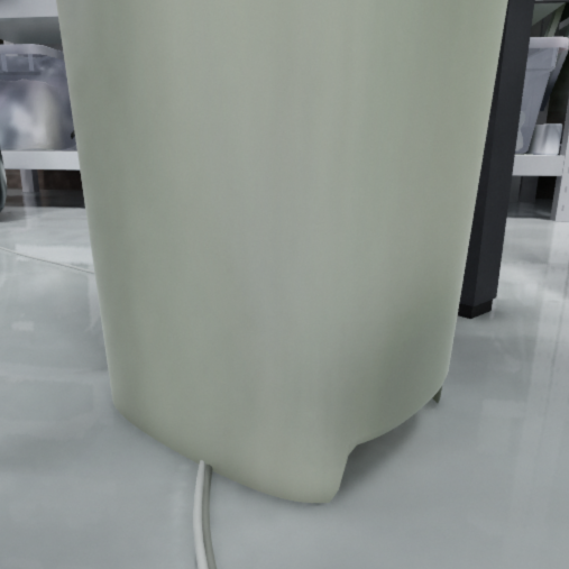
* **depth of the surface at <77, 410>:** 15.4 in
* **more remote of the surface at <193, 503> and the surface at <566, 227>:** The surface at <566, 227>
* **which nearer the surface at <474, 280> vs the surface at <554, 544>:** The surface at <554, 544>
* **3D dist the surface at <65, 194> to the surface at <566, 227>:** 71.7 in
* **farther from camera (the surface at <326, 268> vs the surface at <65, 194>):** The surface at <65, 194>
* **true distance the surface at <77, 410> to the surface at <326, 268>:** 9.8 in
